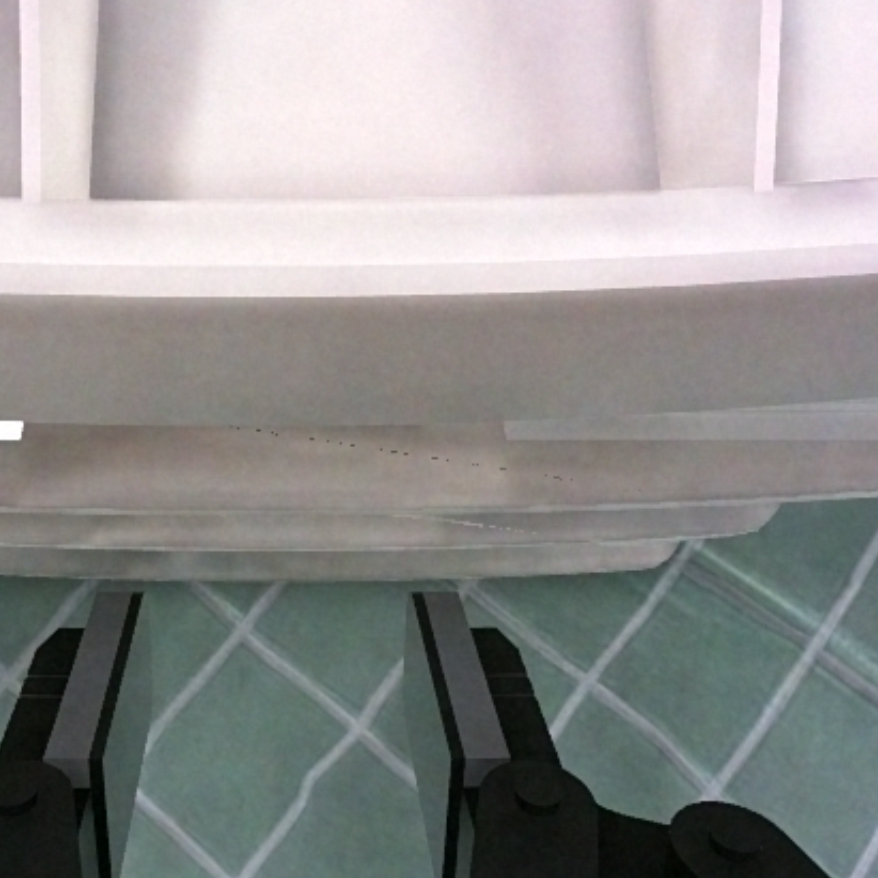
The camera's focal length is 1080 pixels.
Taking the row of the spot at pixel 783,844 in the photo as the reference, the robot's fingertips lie above it.
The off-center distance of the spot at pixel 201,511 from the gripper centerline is 1cm left.
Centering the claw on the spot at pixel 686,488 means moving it 6cm right and 2cm up.
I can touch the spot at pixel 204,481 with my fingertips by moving 1cm left, 2cm up and 2cm forward.
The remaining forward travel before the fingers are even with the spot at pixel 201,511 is 2cm.
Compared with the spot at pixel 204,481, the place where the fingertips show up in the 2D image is lower.
